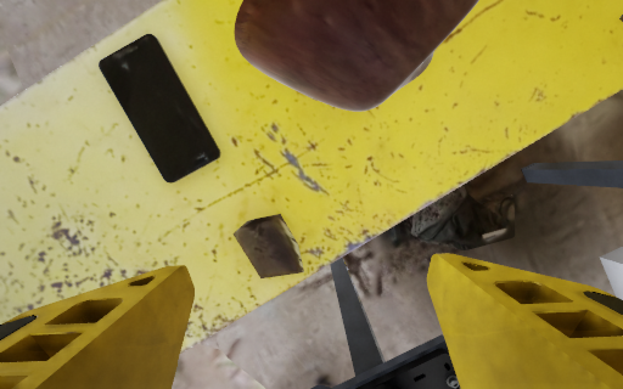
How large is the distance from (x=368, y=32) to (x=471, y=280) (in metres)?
0.186

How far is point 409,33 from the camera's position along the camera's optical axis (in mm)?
199

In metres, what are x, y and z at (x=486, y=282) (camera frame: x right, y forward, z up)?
(0.042, 0.069, -0.021)

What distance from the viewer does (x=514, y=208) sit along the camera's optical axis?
2.671ft

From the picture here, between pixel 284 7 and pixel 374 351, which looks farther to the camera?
pixel 374 351

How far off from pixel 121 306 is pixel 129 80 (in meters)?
0.321

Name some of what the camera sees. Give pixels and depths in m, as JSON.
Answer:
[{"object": "black phone", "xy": [135, 80], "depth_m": 0.306}, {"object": "dark brown block", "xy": [273, 257], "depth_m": 0.303}]

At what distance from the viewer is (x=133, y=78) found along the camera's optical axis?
30.6 centimetres

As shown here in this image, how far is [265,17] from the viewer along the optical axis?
0.199 metres

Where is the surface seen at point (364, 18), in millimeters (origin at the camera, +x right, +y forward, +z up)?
(36, 193, 119)

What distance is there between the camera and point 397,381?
0.337 m

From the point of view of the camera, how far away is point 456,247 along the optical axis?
813 millimetres

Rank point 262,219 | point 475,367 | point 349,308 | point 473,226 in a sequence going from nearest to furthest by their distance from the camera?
point 475,367 < point 262,219 < point 349,308 < point 473,226

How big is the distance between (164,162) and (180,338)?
0.888 feet

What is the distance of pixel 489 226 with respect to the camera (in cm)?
81.1

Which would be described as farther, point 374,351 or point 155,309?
point 374,351

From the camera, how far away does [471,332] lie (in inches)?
2.82
